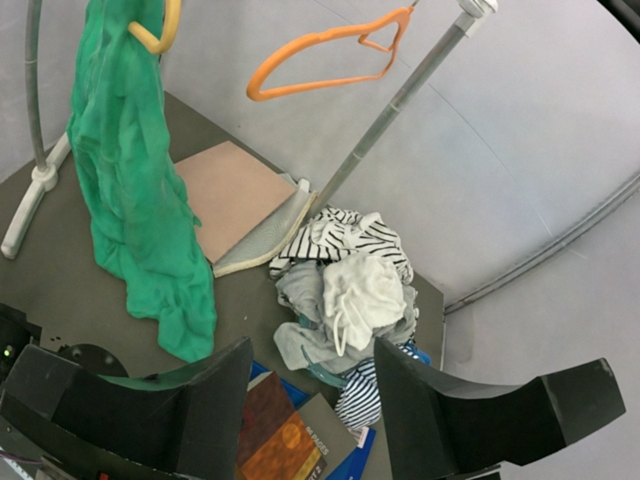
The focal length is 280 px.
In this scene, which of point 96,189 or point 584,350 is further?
point 584,350

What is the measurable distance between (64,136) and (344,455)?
848 millimetres

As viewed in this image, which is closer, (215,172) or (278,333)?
(278,333)

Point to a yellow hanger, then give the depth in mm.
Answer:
[152, 47], 127 mm

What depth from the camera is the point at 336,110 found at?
0.595m

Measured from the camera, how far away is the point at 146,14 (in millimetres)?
140

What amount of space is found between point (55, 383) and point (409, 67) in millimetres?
634

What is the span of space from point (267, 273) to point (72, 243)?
1.280 ft

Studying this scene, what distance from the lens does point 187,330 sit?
14.77 inches

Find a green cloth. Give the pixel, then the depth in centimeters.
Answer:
(137, 139), 23.6 centimeters

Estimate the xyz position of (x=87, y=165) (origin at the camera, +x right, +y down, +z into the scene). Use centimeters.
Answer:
(-31.1, -9.9, 26.8)

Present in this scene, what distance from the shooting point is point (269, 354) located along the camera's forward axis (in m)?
0.454

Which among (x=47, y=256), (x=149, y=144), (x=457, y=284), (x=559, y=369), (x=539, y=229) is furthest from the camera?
(x=457, y=284)

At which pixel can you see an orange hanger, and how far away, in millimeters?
(269,63), 153 millimeters

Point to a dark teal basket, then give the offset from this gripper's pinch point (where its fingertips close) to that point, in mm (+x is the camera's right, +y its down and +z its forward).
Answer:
[315, 372], offset (-5, 147, 245)

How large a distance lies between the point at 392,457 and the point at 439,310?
77.6 cm

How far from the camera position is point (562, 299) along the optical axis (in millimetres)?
473

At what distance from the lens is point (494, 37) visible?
0.365 meters

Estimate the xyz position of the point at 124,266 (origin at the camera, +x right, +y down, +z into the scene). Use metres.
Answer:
(-0.308, 0.042, 0.357)

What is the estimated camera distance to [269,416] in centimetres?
29.7

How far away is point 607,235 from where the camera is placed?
16.35 inches

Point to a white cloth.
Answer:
[370, 278]
